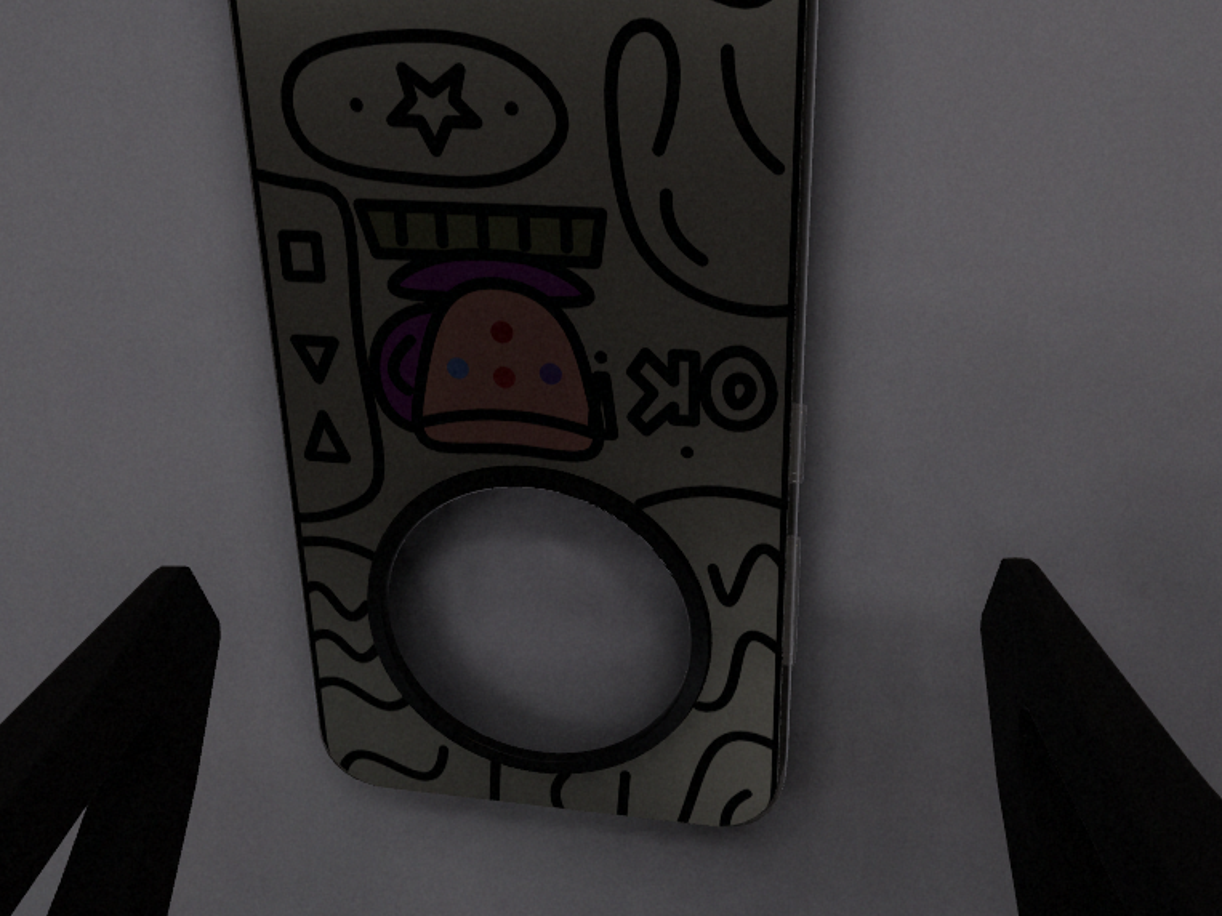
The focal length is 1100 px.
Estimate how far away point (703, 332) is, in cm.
15.4
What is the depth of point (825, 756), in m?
0.187
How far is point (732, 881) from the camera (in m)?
0.198
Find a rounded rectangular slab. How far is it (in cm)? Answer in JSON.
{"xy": [438, 63], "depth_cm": 14.8}
